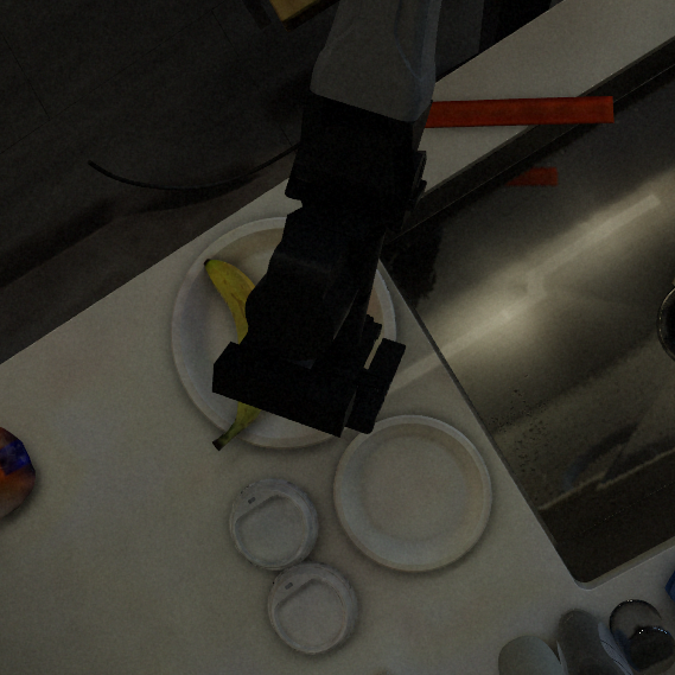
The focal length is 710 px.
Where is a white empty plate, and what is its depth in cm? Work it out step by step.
Pixel: (426, 471)
Edges: (333, 494), (492, 494)
Size in pixels = 492 - 333 = 159 px
True size: about 15.3 cm
Distance = focal length * true size / size in pixels = 710 * 15.3 / 159 = 68.3 cm
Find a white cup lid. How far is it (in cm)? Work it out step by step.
Pixel: (266, 522)
Edges: (241, 492), (305, 556)
Size in pixels = sqrt((305 - 241)^2 + (556 - 492)^2) = 91 px
True size: about 9.1 cm
Distance = focal length * true size / size in pixels = 710 * 9.1 / 91 = 71.0 cm
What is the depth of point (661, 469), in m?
0.83
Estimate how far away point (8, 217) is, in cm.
170.6
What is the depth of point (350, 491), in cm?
70.4
